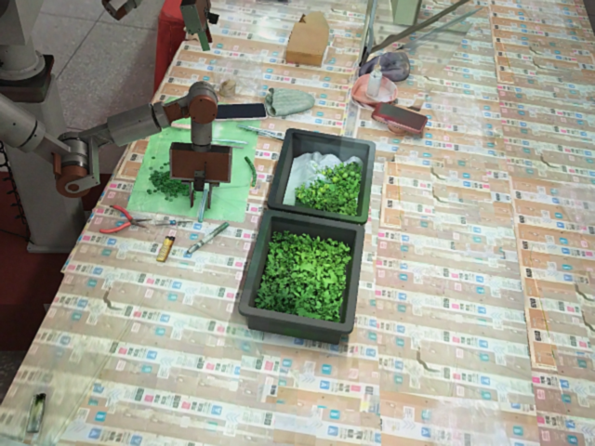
Input: Hey, how wide's the brown cardboard box (metres)? Leave out the unit.
Output: 0.13
Input: Order the brown cardboard box and the crumpled white liner at (299, 164) by distance to the camera: which is closest?
Output: crumpled white liner
